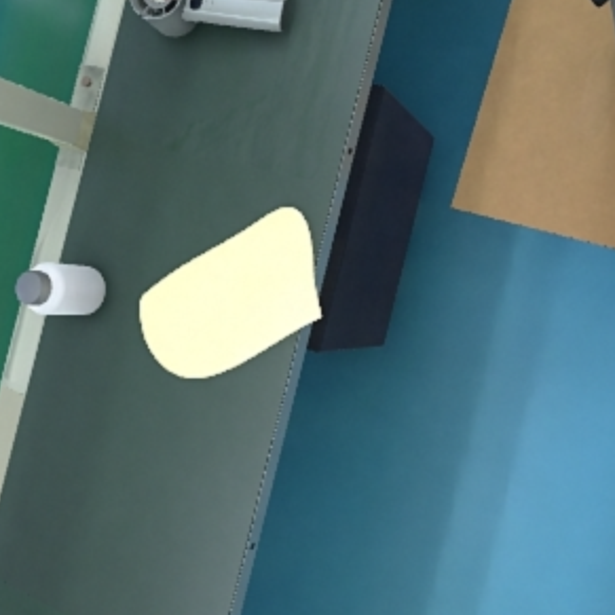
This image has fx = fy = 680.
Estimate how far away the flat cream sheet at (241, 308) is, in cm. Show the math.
Actual size ≈ 11.6 cm
Endpoints: (208, 251), (264, 348)
Apparent size = sqrt((264 - 208)^2 + (348 - 251)^2) = 112 px
Depth = focal length * actual size / apparent size = 680 * 11.6 / 112 = 70.4 cm
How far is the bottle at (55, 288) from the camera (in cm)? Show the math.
Actual size ≈ 9.2 cm
Endpoints: (14, 288), (105, 288)
Apparent size = 105 - 14 = 91 px
Depth = focal length * actual size / apparent size = 680 * 9.2 / 91 = 68.7 cm
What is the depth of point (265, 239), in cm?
68.2
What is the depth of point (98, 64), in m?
0.781
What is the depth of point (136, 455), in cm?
71.1
